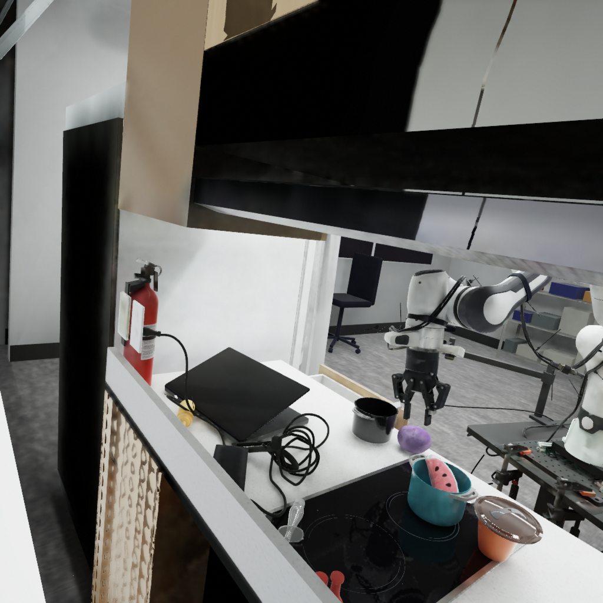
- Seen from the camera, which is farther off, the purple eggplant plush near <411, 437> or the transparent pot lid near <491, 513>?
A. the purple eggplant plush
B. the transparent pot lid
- A
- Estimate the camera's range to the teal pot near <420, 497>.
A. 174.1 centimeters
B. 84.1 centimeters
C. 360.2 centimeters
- B
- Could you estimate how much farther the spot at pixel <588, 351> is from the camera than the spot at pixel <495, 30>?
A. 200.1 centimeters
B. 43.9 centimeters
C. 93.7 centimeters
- C
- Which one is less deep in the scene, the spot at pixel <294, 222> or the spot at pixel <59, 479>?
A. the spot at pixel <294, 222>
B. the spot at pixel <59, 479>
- A
